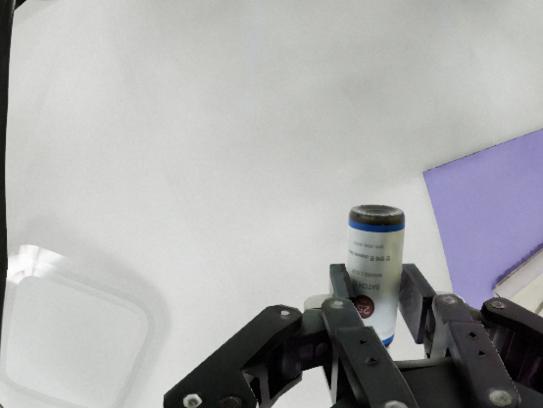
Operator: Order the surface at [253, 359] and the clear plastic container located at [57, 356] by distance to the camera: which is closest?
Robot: the surface at [253, 359]
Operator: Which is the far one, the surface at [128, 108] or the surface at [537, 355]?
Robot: the surface at [128, 108]
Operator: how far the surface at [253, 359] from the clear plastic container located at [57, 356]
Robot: 0.261 metres
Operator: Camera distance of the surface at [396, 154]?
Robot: 0.245 metres
